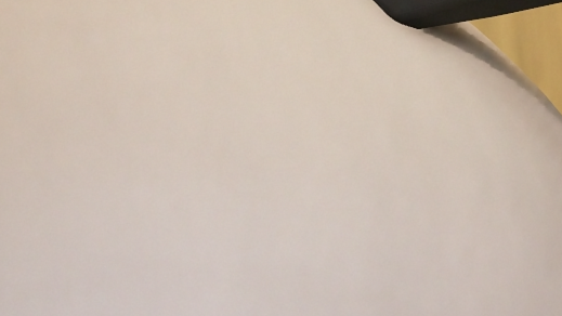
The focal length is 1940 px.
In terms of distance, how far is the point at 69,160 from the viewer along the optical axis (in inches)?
10.20

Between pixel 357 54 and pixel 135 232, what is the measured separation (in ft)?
0.16

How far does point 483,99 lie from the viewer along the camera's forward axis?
29.1 centimetres

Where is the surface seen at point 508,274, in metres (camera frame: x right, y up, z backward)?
(0.031, -0.016, -0.268)

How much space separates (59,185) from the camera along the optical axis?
0.26m

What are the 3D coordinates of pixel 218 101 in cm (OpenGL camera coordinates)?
(-0.9, 0.8, -26.6)

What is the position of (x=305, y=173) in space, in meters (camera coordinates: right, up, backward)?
(0.003, -0.002, -0.261)

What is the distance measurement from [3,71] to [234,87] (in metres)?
0.03

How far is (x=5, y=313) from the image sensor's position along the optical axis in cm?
24.7

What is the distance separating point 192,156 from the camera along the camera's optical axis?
260 millimetres

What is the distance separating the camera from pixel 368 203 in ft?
0.86

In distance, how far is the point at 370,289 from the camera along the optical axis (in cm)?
25.5

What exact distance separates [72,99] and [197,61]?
0.02 metres

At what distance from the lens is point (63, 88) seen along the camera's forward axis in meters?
0.27

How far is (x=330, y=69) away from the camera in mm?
276
